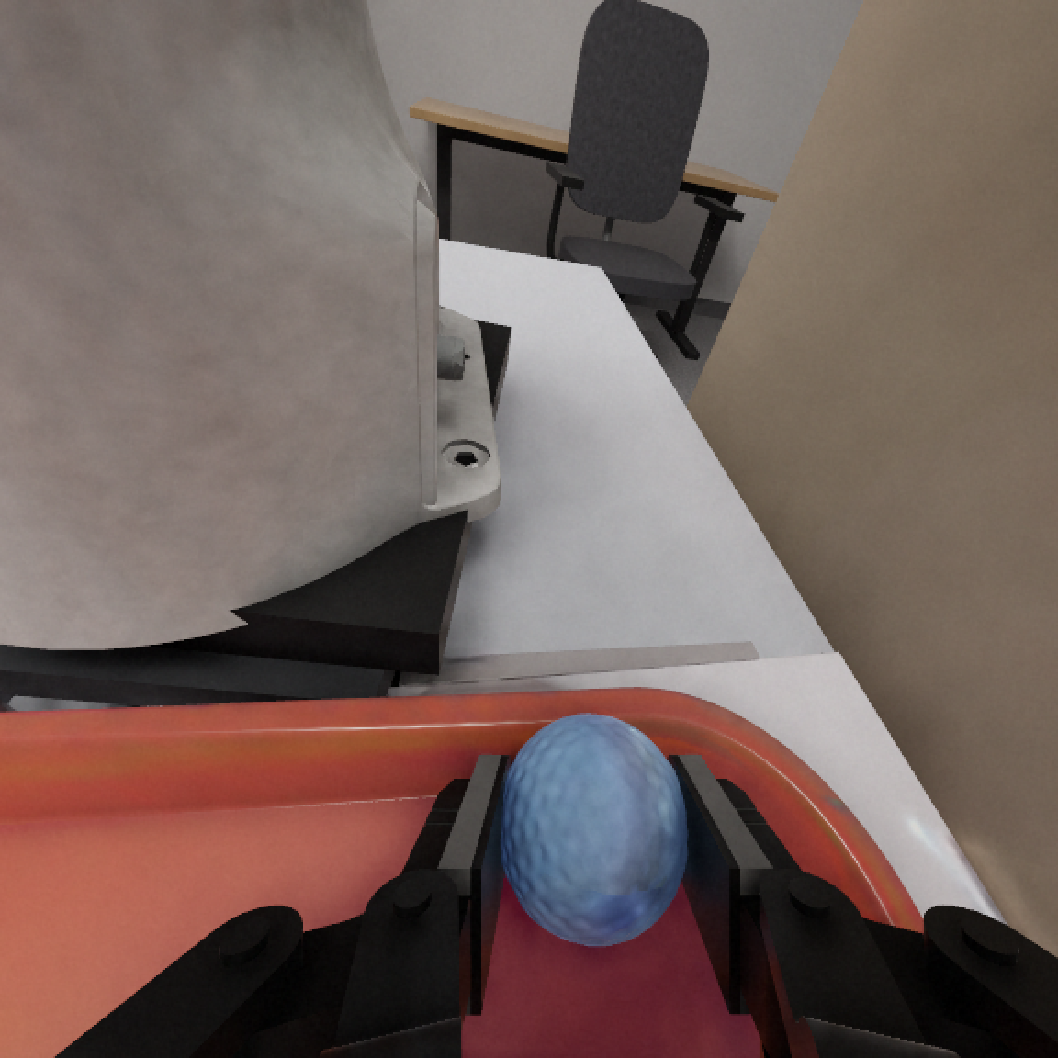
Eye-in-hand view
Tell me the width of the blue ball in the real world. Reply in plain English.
36 mm or so.
